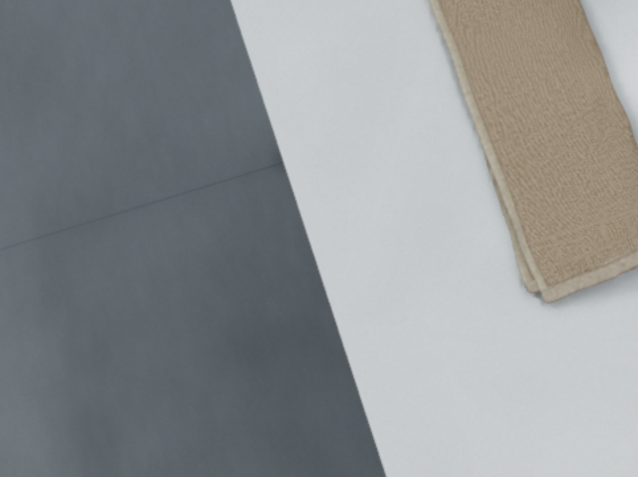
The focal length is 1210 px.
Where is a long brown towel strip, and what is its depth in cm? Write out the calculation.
Pixel: (512, 8)
Opposite edges: (458, 78), (592, 32)
Size in pixels = √((592 − 458)² + (78 − 32)²) = 142 px
Actual size ≈ 16.7 cm
Depth = focal length × actual size / size in pixels = 1210 × 16.7 / 142 = 142.3 cm
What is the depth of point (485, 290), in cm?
129.4
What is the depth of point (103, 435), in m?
2.102
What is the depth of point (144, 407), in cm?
212.0
